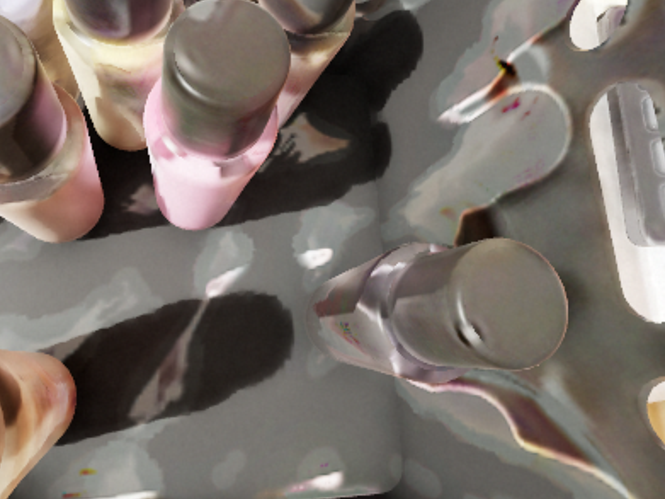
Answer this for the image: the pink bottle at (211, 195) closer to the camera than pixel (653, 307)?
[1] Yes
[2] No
[1] Yes
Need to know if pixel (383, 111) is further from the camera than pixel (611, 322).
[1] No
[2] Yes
[2] Yes
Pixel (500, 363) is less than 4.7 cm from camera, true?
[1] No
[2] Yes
[1] No
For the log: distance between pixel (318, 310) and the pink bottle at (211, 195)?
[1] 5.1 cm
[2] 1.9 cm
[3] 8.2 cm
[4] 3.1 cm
[1] 5.1 cm
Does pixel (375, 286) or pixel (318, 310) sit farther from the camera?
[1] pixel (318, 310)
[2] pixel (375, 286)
[1] pixel (318, 310)
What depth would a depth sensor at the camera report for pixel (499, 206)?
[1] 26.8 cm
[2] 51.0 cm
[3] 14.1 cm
[3] 14.1 cm
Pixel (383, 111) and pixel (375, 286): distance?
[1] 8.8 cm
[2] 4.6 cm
[1] 8.8 cm
